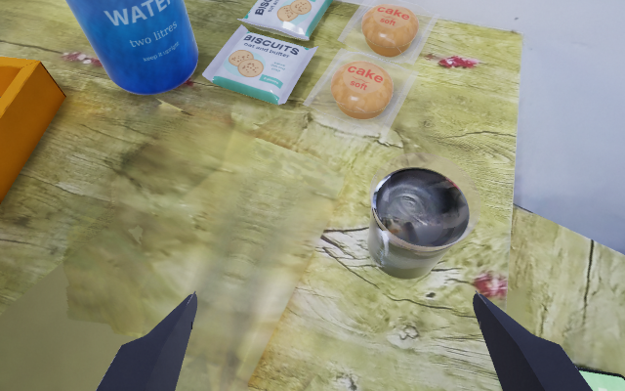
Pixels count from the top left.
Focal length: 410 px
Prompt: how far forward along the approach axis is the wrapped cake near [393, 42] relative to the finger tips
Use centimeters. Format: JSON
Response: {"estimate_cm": 34.5}

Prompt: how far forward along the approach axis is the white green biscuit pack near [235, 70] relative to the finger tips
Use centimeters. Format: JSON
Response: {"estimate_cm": 32.2}

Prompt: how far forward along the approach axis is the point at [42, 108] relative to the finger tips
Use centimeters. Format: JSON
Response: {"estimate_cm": 29.0}

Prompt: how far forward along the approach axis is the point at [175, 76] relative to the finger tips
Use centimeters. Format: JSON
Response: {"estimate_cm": 32.4}

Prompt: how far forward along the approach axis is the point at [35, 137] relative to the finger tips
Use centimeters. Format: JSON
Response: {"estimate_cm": 27.4}

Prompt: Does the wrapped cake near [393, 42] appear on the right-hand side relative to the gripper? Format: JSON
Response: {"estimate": true}

